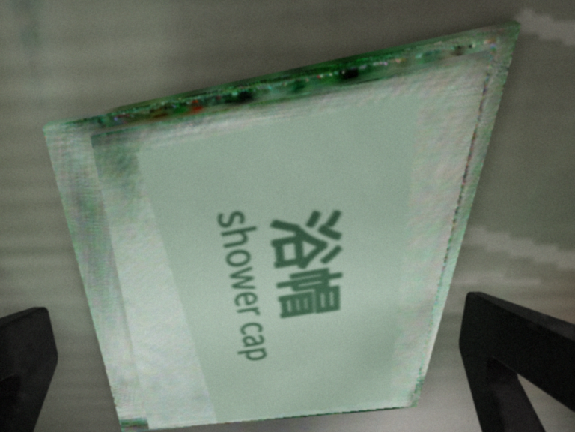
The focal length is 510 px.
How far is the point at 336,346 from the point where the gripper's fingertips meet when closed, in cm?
2.4

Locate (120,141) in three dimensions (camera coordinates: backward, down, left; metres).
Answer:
(-0.095, -0.014, 0.031)

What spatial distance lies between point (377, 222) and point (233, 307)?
39 millimetres

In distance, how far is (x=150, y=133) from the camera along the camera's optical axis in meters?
0.09

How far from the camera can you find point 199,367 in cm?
12.8

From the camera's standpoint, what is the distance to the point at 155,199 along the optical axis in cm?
10.2

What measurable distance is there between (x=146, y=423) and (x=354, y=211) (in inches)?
3.60

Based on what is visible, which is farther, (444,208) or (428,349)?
(428,349)

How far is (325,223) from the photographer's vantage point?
0.343 feet

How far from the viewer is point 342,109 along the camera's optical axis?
9.1 centimetres

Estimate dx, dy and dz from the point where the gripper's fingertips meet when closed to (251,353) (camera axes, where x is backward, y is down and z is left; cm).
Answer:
(-1.6, 1.0, 0.2)

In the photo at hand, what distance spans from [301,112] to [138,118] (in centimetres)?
3.1

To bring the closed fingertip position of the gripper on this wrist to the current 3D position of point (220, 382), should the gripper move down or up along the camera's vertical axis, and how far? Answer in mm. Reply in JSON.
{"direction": "down", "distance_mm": 19}

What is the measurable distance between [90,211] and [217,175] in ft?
0.10

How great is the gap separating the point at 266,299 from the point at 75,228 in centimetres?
4.4

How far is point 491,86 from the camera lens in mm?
92

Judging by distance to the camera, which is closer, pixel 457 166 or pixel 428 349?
pixel 457 166

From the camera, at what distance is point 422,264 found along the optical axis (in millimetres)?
110

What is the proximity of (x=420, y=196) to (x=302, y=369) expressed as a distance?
0.182ft

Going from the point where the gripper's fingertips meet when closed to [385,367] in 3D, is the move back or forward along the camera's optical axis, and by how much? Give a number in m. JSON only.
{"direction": "forward", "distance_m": 0.018}

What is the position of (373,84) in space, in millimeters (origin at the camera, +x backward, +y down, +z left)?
(-89, -23, -15)

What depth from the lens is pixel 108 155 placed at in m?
0.10

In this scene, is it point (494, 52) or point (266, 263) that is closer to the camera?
point (494, 52)

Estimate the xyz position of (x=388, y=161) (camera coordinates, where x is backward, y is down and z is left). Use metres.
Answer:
(-0.097, -0.010, -0.019)

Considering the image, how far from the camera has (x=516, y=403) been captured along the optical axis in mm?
93
